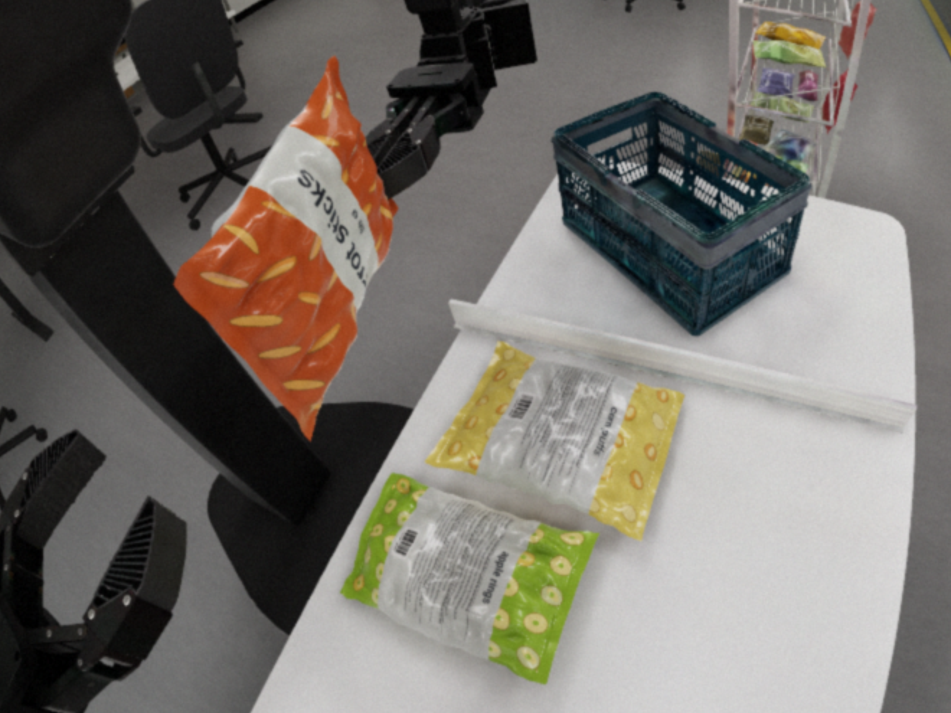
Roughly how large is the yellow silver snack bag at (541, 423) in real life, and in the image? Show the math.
True span: about 23.6 cm
Edges: (469, 397), (663, 468)
Span in pixels = sqrt((663 - 469)^2 + (468 - 397)^2) = 207 px
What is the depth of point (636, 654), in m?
0.488
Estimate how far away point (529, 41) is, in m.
0.597
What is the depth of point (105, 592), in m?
0.196
